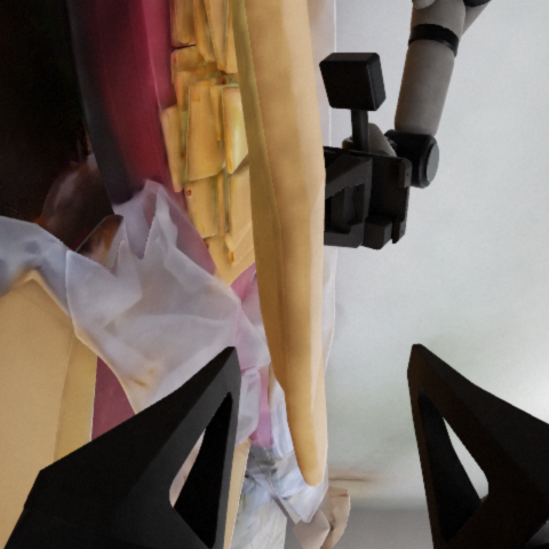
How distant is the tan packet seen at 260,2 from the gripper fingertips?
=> About 106 mm straight-line.
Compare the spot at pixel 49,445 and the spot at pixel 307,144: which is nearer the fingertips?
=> My pick is the spot at pixel 307,144.
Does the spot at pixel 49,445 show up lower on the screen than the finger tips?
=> Yes.
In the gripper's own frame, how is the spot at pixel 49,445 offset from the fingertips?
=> Move 316 mm left, 242 mm down and 79 mm forward.
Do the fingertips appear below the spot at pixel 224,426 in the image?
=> No.
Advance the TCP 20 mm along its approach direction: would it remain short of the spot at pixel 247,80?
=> no
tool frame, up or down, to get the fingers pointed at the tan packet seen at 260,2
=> Shift up.
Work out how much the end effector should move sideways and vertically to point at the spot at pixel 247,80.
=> Just 19 mm left and 85 mm up.
